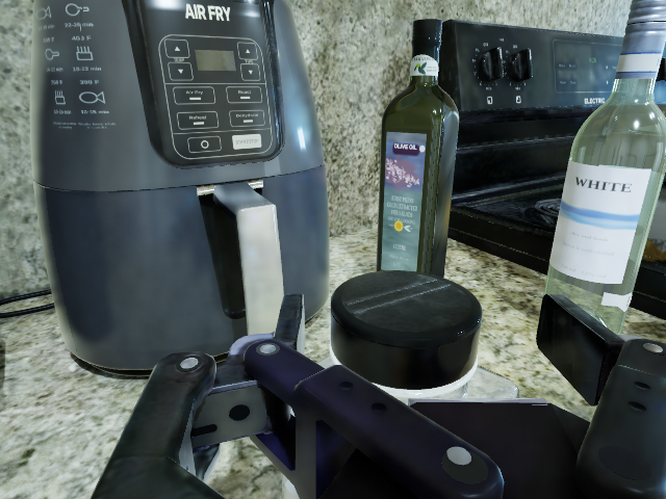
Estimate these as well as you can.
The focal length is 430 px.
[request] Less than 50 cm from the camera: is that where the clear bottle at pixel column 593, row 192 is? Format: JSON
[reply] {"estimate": true}
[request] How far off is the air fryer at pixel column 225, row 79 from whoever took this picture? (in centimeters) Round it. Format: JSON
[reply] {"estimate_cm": 31}
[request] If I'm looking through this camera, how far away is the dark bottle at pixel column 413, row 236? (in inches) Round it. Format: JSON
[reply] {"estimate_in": 20}
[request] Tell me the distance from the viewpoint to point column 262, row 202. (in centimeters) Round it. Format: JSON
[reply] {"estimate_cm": 30}
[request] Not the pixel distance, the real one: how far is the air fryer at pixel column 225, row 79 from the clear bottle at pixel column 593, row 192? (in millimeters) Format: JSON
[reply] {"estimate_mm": 322}
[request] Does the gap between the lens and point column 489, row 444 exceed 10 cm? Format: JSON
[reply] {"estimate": false}
